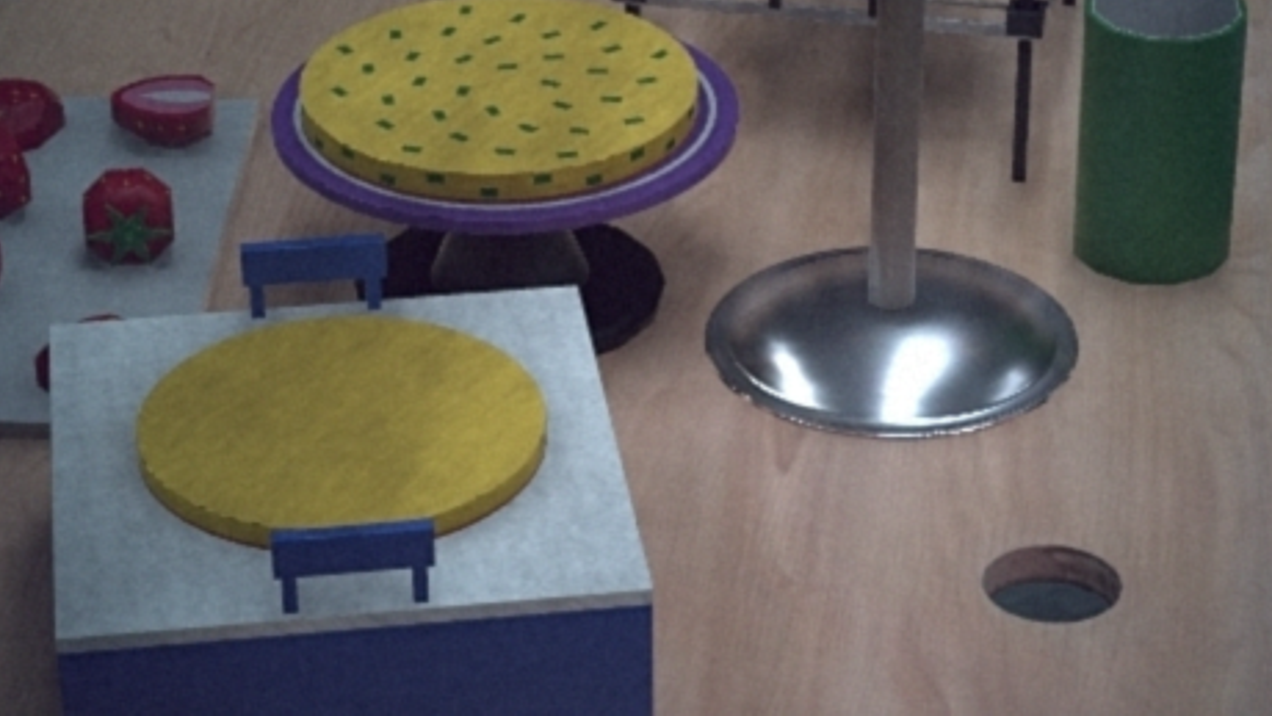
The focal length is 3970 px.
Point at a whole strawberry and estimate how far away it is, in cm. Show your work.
Location: (131, 230)
Endpoints: (128, 168), (128, 265)
Span in the image = 265 - 168 = 97 px
True span ≈ 3.9 cm
Depth = focal length × true span / span in the image = 3970 × 3.9 / 97 = 159.6 cm
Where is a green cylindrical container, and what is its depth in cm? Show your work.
Location: (1151, 95)
Endpoints: (1078, 124), (1238, 132)
Span in the image = √((1238 - 1078)² + (132 - 124)²) = 160 px
True span ≈ 6.4 cm
Depth = focal length × true span / span in the image = 3970 × 6.4 / 160 = 158.8 cm
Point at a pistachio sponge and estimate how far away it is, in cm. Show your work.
Location: (499, 114)
Endpoints: (302, 99), (699, 99)
Span in the image = 699 - 302 = 397 px
True span ≈ 15.4 cm
Depth = focal length × true span / span in the image = 3970 × 15.4 / 397 = 154.0 cm
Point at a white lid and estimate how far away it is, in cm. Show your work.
Location: (125, 551)
Endpoints: (52, 456), (608, 410)
Span in the image = √((608 - 52)² + (456 - 410)²) = 558 px
True span ≈ 19.1 cm
Depth = focal length × true span / span in the image = 3970 × 19.1 / 558 = 135.9 cm
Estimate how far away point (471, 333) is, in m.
1.427
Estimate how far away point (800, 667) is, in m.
1.380
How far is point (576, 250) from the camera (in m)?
1.593
